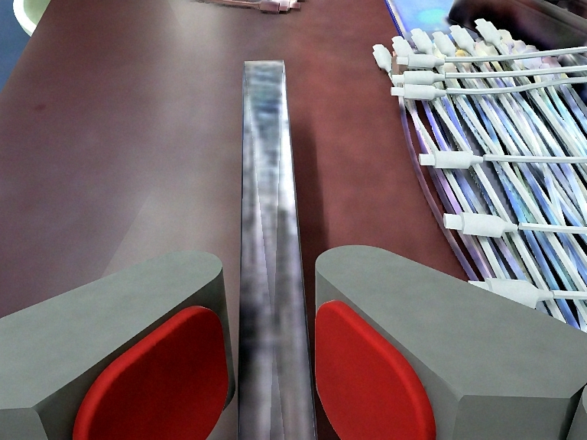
[request] Give the range difference of the white cable located at [489, 221] relative to the grey metal bar located at [264, 289]. Tell me briefly.
[reply] My estimate is 0.032 m.
[request] Give the range difference of pixel [33, 88] relative to pixel [586, 232]. Tell me briefly.
[reply] My estimate is 0.072 m.
[request] Give the range difference of pixel [54, 167] relative to pixel [360, 438]. Tell me briefly.
[reply] My estimate is 0.103 m.
[request] How far away does pixel [575, 41] sit from the point where this was shot? Tell me briefly.
[reply] I'd estimate 0.191 m.
[request] If you measured straight from the white cable located at [489, 221] to the grey metal bar located at [264, 289] with a ruler, what would you get? Tell me briefly.
[reply] Close to 0.087 m.
[request] depth check: pixel [307, 96] vs pixel [188, 231], which is farther
Tell me briefly.
[reply] It's pixel [307, 96].
[request] Please give distance of pixel [586, 232] from pixel [54, 167]. Tell me briefly.
[reply] Just about 0.220 m.
[request] Q: distance between pixel [33, 88] and pixel [307, 96]? Tell me briefly.
[reply] Around 0.150 m.
